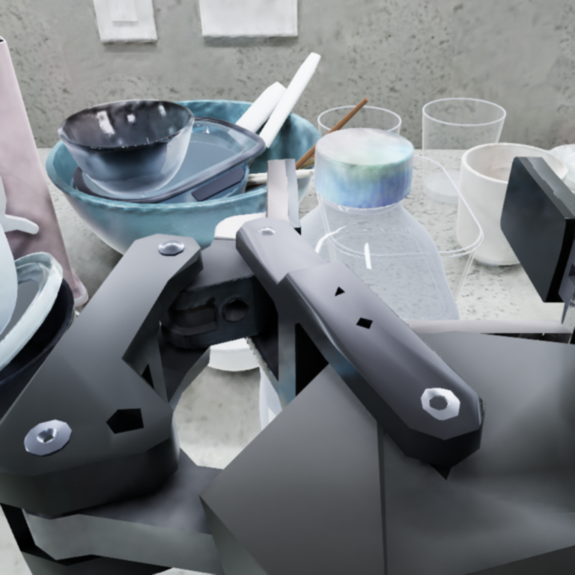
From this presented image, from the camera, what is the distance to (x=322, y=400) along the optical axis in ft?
0.29

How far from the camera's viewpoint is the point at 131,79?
80.6 centimetres

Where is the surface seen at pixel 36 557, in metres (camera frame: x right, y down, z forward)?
(-0.035, 0.037, 0.085)

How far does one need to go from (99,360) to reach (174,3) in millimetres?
758

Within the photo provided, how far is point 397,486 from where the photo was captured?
7.3 centimetres

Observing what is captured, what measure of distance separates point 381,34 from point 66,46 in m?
0.40

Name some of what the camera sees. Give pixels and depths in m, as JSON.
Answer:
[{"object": "small dark bowl", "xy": [112, 142], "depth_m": 0.584}, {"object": "white utensil", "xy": [263, 101], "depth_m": 0.660}]

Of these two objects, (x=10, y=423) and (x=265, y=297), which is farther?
(x=265, y=297)

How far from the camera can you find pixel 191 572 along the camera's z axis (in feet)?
1.16

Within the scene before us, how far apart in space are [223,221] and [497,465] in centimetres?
8.1

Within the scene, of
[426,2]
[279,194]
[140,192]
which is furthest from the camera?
[426,2]

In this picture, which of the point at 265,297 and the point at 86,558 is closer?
the point at 86,558

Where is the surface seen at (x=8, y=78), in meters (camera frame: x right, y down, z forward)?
(-0.206, -0.154, 0.452)

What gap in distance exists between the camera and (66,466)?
2.91 inches

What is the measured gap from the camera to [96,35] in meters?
0.78

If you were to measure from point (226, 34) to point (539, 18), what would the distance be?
38.1 cm

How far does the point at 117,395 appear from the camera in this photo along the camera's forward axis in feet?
0.28

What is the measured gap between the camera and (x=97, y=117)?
1.876ft
